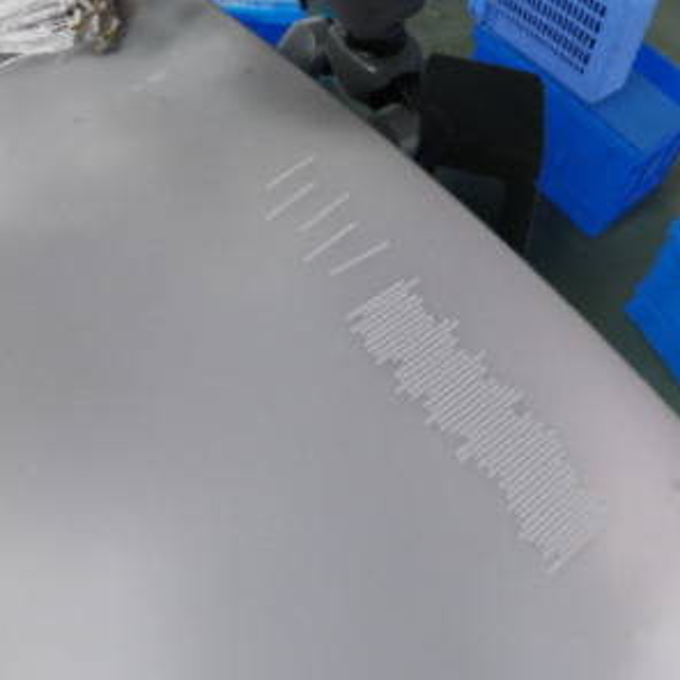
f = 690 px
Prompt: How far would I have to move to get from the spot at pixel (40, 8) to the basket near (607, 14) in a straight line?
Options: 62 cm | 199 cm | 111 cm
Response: 111 cm

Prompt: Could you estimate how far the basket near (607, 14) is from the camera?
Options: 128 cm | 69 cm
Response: 128 cm

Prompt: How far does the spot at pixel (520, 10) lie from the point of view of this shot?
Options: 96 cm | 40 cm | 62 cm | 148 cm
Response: 148 cm

